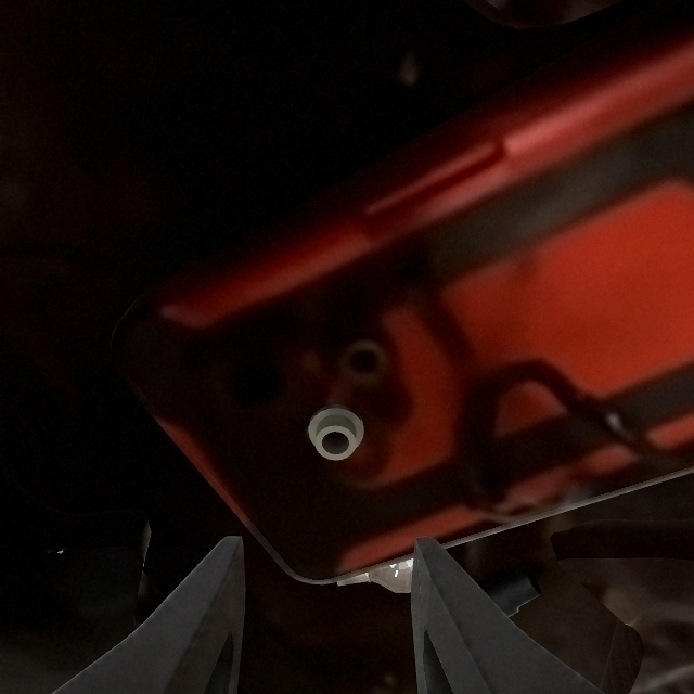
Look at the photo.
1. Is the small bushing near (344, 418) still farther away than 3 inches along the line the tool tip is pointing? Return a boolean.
False
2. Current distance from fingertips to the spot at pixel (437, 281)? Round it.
Around 2 inches to the spot at pixel (437, 281).
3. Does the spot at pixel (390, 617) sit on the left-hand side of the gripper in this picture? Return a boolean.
False
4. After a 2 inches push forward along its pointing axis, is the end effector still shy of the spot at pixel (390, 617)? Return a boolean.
True
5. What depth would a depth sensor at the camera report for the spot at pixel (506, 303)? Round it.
5 inches from the camera.
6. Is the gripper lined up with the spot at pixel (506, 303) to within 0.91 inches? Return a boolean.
False
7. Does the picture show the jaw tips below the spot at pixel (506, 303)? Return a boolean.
True.
